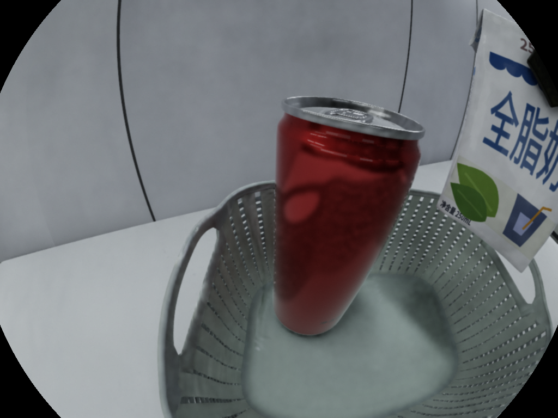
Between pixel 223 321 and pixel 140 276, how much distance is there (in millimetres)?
126

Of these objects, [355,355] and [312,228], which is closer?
[312,228]

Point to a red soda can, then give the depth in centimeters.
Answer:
(353, 203), 5.9 centimeters

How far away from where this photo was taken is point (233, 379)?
0.315ft

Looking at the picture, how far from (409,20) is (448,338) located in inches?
17.31

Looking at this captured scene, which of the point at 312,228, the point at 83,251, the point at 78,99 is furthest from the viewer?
the point at 83,251

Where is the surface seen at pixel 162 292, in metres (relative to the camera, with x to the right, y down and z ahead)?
(-0.107, 0.076, 0.160)

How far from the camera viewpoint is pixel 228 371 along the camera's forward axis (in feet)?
0.309

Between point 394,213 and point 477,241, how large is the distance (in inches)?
5.64

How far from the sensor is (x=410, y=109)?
1.005 ft

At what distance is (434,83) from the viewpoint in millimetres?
292

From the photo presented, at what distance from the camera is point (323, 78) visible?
220 millimetres

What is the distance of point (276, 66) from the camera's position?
191 mm

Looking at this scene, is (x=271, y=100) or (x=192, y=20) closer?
(x=192, y=20)

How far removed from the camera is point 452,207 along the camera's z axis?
7.8cm

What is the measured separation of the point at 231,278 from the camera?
0.125 metres

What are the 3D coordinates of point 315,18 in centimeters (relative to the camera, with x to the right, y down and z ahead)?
(4.3, -22.2, 16.7)

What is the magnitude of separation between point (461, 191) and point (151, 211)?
0.293 m
